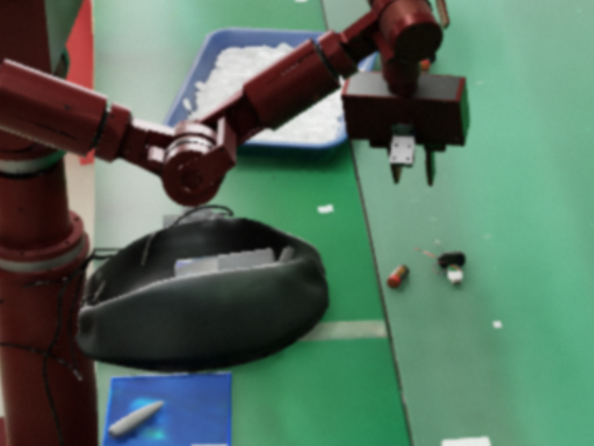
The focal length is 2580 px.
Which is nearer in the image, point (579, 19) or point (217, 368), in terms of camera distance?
point (217, 368)

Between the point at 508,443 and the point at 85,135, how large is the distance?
57.5cm

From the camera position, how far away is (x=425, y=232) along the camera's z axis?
3.25m

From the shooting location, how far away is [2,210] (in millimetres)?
3326

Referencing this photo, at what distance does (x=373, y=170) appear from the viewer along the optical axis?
3396mm

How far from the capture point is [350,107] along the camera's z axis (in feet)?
9.95

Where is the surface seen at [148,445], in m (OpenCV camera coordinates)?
(-0.164, 0.246, 2.861)

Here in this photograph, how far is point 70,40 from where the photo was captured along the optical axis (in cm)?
492.6

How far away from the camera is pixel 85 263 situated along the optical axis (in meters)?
3.22

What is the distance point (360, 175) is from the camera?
3.39 metres

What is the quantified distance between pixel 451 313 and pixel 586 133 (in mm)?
474

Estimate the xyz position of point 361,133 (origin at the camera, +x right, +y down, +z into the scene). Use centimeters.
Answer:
(7.7, -10.5, 306.1)

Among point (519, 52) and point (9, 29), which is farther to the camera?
point (519, 52)

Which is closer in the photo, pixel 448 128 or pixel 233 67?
pixel 448 128

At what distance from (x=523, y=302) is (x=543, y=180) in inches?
11.67

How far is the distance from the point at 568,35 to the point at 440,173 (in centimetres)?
43.3

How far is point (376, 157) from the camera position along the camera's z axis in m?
3.43
